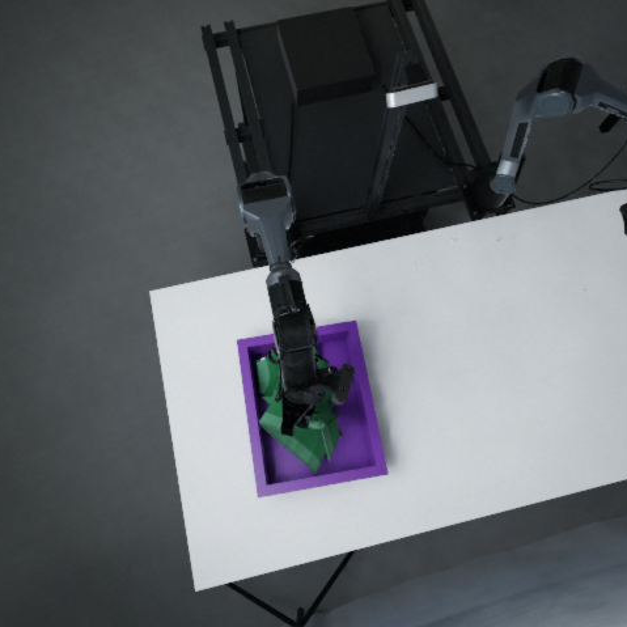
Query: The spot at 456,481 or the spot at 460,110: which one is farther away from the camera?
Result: the spot at 460,110
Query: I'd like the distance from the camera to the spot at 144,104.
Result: 7.7 ft
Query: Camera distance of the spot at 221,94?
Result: 4.9 ft
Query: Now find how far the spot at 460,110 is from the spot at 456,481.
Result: 3.3 ft
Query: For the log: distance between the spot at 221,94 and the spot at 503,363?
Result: 3.5 ft
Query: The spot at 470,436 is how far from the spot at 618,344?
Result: 1.5 ft
